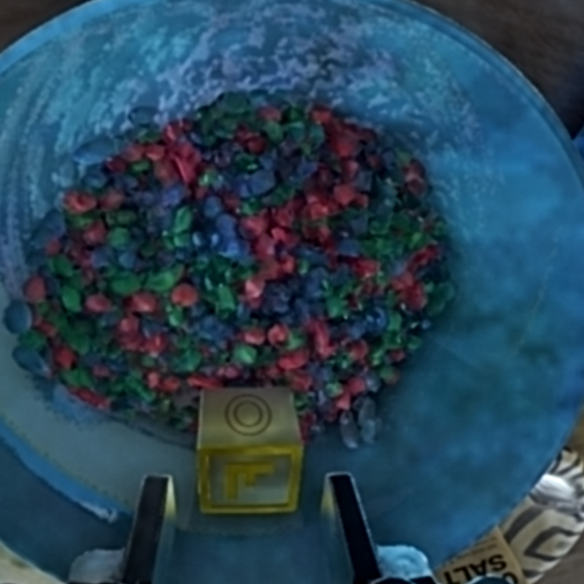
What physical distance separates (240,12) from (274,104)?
0.138 feet

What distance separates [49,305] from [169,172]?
0.06 metres

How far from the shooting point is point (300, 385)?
0.525 ft

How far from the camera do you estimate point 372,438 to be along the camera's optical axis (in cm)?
16.4

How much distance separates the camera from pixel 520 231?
0.11 m

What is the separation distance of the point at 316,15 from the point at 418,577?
12.0cm

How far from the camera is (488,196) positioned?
114 millimetres

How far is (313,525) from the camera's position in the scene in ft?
0.51

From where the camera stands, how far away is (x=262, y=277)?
5.60 inches

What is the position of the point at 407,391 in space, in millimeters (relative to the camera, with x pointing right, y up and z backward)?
(40, -35, -163)

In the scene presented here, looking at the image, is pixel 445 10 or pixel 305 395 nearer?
pixel 445 10

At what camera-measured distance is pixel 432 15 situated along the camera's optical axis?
71mm

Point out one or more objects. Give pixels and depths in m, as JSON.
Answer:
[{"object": "toy block", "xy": [267, 443], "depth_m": 0.135}]

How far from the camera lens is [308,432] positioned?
0.17 metres

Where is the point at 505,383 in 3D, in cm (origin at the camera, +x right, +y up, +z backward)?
(6.2, -3.0, -13.4)

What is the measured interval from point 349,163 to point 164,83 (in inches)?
1.93

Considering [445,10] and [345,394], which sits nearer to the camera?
[445,10]

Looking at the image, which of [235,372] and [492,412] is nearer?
[492,412]
